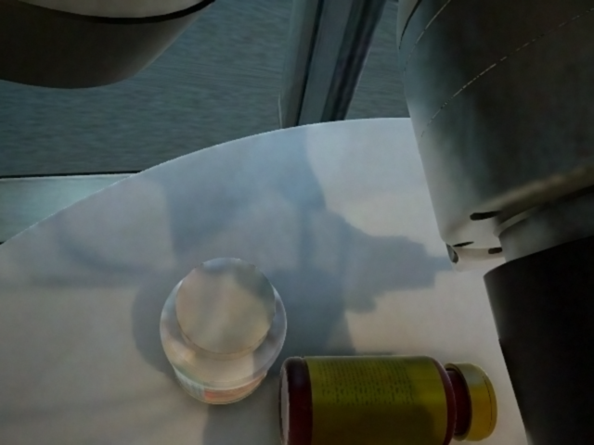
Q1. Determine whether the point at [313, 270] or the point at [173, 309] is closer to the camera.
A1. the point at [173, 309]

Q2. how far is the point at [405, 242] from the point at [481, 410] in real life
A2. around 12.0 cm

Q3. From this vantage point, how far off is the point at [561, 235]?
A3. around 8.4 cm

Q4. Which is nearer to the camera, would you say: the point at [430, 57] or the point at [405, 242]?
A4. the point at [430, 57]

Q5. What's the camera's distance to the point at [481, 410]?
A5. around 24.0 cm

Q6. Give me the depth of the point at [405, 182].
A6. around 35.0 cm

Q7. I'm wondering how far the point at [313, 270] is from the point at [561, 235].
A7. around 22.8 cm

